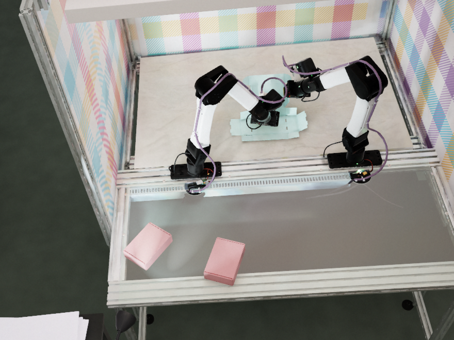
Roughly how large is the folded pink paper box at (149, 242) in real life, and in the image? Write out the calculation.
Real size ≈ 15.5 cm
Opposite edges: (133, 262), (162, 229)
Size in pixels = √((162 - 133)² + (262 - 229)²) = 44 px
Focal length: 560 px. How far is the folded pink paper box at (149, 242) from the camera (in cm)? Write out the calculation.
Depth = focal length · real size / size in pixels = 560 · 15.5 / 44 = 197.3 cm
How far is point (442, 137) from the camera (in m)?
2.083
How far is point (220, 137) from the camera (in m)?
2.309
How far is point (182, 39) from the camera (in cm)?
264.8
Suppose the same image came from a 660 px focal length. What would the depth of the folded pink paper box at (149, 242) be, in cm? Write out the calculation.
Depth = focal length · real size / size in pixels = 660 · 15.5 / 44 = 232.5 cm
